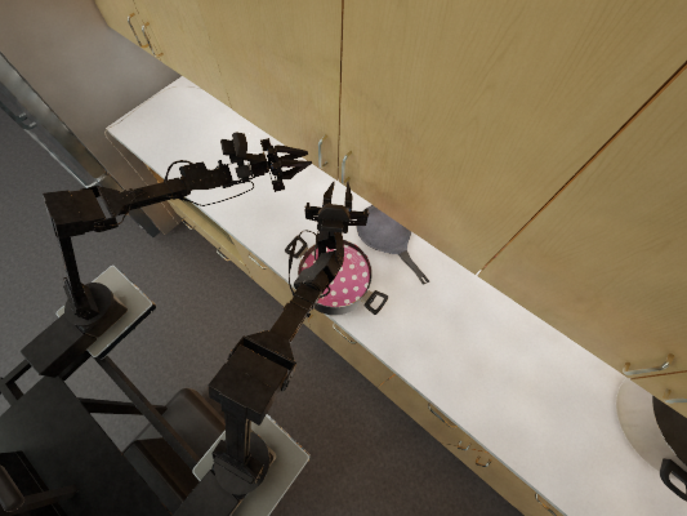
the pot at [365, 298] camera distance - 110.4 cm
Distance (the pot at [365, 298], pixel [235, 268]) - 129.6 cm
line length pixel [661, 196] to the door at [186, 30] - 113.0 cm
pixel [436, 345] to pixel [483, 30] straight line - 89.2 cm
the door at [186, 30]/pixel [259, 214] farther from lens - pixel [259, 214]
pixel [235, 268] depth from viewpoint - 214.9 cm
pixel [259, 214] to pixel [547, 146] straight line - 101.2 cm
